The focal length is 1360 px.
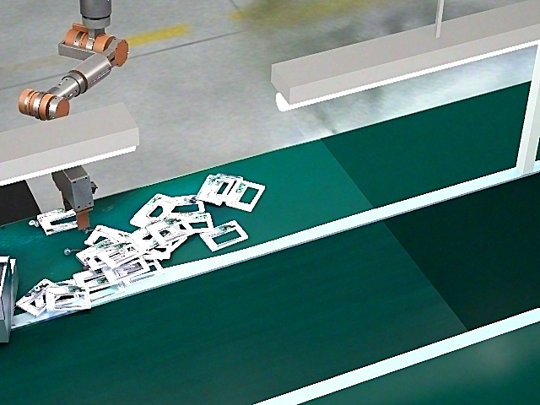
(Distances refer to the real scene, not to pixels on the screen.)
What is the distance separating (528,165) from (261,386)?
945 millimetres

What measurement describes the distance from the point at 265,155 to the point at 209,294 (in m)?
0.495

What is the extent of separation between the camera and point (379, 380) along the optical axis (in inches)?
110.18

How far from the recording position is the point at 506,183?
10.806 ft

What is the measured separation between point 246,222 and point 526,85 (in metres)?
0.923

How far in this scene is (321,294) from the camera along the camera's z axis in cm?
299.2

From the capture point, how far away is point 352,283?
9.914ft

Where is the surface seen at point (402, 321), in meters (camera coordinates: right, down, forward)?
(0.287, 0.256, 2.937)

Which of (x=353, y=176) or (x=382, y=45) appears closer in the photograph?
(x=382, y=45)

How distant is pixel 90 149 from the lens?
176.9 centimetres

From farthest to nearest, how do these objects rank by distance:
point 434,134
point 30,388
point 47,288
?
point 434,134, point 47,288, point 30,388

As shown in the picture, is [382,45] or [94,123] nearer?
[94,123]

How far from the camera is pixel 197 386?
2.783 metres

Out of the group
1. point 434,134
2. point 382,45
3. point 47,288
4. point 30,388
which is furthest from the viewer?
point 434,134

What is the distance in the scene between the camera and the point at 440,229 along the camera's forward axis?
316.4 centimetres

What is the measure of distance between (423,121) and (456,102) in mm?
126

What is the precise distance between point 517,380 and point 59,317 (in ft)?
3.213

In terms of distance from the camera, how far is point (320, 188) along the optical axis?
3257mm

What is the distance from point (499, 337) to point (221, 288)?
0.613 metres

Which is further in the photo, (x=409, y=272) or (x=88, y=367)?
(x=409, y=272)

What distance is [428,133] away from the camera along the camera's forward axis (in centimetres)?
342.7

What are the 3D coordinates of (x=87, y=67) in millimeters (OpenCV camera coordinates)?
(-408, -301, 3036)

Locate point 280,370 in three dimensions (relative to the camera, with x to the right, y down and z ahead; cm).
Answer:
(2.2, 35.0, 282.1)
